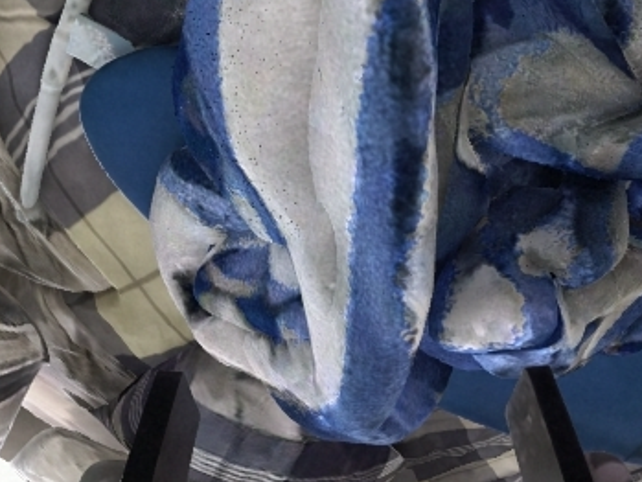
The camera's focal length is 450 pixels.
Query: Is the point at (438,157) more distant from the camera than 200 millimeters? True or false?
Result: False
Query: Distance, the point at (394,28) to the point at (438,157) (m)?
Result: Around 0.060 meters, point to point.
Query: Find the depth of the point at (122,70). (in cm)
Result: About 26.3 centimeters.
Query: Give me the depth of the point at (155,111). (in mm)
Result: It's 280 millimeters away.
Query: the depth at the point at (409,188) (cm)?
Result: About 15.4 centimeters.
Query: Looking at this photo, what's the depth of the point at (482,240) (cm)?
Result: That's 21.0 centimeters.
